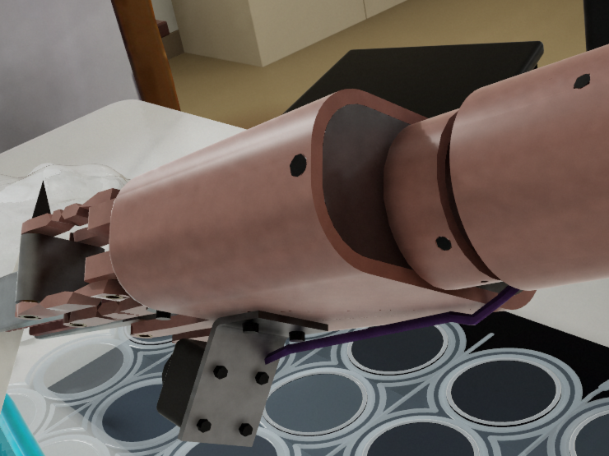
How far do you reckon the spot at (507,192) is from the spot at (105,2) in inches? About 42.7 inches
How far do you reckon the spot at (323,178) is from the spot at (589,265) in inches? About 2.3 inches
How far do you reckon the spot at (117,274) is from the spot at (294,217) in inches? About 2.8 inches
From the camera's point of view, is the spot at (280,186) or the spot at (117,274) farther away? The spot at (117,274)
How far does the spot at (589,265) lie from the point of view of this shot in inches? About 8.3 inches
